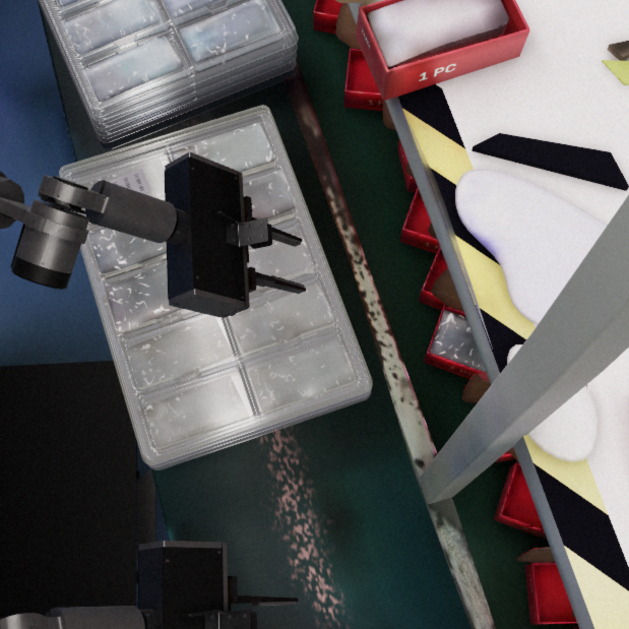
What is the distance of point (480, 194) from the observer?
0.829 metres

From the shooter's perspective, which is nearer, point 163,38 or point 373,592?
point 373,592

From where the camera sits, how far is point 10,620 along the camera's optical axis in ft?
2.511

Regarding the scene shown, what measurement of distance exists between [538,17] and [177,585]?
2.096ft

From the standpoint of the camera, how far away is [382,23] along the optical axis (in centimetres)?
84.8

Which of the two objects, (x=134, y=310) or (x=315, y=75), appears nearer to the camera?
(x=134, y=310)

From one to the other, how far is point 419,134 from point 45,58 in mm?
1565

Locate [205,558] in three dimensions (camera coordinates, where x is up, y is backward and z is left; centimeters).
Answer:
(-23.9, -91.2, 10.7)

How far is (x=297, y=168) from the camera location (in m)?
1.316

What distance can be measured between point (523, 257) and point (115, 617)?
480 mm

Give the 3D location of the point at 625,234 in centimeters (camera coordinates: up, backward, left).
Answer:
(3.5, -40.5, -13.4)

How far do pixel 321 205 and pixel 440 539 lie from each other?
47.5 cm

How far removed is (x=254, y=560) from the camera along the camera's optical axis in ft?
3.754

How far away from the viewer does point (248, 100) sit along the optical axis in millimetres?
1352

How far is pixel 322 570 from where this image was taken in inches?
44.86

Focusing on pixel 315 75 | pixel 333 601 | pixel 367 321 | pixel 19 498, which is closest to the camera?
pixel 333 601

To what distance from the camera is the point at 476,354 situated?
118.4cm

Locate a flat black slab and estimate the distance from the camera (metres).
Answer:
(535, 156), 0.840 metres
